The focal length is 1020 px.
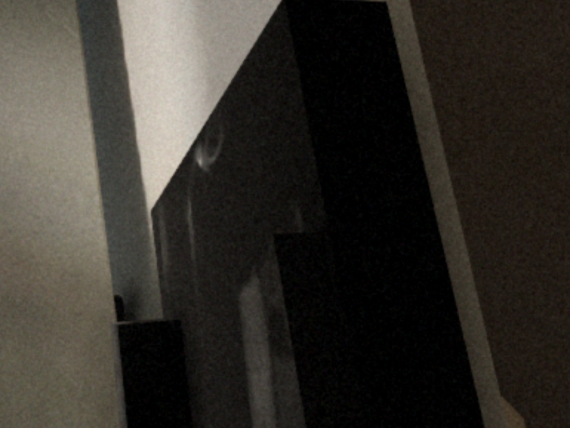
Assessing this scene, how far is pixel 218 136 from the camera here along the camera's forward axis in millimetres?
199

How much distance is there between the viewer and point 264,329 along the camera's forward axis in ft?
0.505

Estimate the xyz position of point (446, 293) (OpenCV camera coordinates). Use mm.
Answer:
(24, 12, 152)

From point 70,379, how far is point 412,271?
169 millimetres

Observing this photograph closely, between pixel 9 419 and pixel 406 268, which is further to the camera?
pixel 9 419

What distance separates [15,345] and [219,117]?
128 mm

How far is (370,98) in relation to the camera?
0.531 feet

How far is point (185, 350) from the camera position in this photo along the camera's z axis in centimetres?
22.6

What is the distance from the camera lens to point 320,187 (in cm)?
15.3

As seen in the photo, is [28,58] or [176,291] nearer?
[176,291]

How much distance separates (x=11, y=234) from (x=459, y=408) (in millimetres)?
195

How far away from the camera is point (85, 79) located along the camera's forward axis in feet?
1.116

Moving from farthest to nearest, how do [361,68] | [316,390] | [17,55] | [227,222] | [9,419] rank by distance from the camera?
[17,55] > [9,419] > [227,222] > [361,68] > [316,390]

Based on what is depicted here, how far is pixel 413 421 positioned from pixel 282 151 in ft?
0.163

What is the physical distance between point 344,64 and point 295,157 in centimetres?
1.7

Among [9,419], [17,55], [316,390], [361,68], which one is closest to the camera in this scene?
[316,390]

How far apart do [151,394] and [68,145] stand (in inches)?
5.02

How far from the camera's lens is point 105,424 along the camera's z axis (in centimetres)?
29.4

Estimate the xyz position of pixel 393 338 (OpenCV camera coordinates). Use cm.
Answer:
(1.6, 1.8, 14.7)

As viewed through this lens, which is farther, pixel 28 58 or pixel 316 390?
pixel 28 58

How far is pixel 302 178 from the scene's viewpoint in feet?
0.522

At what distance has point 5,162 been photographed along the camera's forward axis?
317 mm

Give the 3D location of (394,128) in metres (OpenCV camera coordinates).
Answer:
(0.017, -0.014, 0.161)
